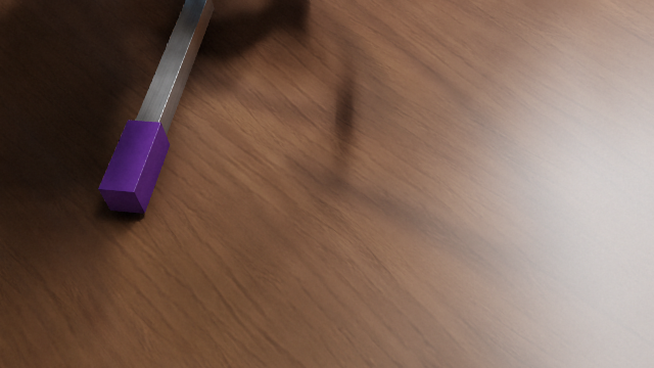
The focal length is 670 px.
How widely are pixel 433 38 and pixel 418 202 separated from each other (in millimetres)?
88

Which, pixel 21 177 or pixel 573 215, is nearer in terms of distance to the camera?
pixel 573 215

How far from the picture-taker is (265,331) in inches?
8.81

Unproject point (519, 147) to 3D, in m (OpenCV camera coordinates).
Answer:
(0.074, -0.014, 0.260)

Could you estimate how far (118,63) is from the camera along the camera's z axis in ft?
0.992

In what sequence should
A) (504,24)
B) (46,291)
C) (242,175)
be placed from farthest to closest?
(504,24)
(242,175)
(46,291)

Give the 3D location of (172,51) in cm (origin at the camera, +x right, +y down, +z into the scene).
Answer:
(-6.6, -5.7, 28.7)

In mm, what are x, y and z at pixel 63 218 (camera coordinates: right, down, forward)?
(-100, 13, 256)

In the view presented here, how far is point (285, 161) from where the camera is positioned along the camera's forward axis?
0.264 m

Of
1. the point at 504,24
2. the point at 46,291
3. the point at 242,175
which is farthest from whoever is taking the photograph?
the point at 504,24

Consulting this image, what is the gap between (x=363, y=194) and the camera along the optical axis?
252 mm

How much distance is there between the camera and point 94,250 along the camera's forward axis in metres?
0.247

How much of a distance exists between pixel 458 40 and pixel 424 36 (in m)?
0.015

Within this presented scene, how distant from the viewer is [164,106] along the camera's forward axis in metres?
0.268

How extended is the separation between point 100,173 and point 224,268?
2.74 inches

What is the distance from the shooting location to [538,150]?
0.258m

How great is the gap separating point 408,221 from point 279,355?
0.067 metres

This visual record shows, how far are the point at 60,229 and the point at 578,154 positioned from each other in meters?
0.198

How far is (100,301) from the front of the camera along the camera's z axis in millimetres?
235

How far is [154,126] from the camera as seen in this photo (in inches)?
10.22

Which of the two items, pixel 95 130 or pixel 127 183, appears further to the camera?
pixel 95 130

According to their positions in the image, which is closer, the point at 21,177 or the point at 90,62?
the point at 21,177

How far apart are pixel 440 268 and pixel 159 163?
115 millimetres
